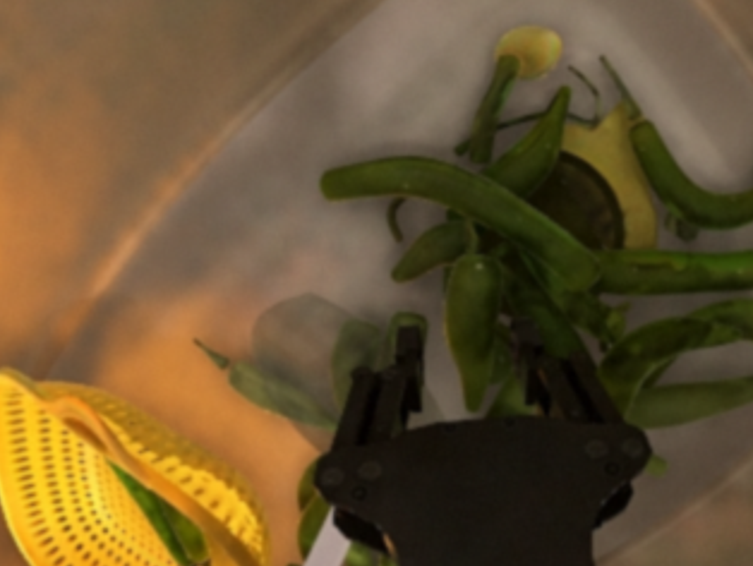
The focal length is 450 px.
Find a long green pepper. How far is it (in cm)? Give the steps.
Location: (396, 169)
Endpoints: (347, 165), (596, 257)
Size in the image = √((596 - 347)² + (257 - 165)²) = 265 px
True size ≈ 11.4 cm
Depth = focal length · true size / size in the image = 450 · 11.4 / 265 = 19.4 cm
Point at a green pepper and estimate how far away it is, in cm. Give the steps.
Location: (468, 353)
Endpoints: (444, 311), (498, 317)
Size in the image = √((498 - 444)² + (317 - 311)²) = 54 px
True size ≈ 2.2 cm
Depth = focal length · true size / size in the image = 450 · 2.2 / 54 = 18.3 cm
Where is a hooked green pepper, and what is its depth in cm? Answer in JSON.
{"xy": [665, 169], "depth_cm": 18.7}
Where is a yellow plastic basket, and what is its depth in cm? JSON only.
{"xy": [89, 416], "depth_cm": 15.0}
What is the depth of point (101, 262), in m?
0.221
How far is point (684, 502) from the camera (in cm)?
20.3
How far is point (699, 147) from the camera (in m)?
0.193
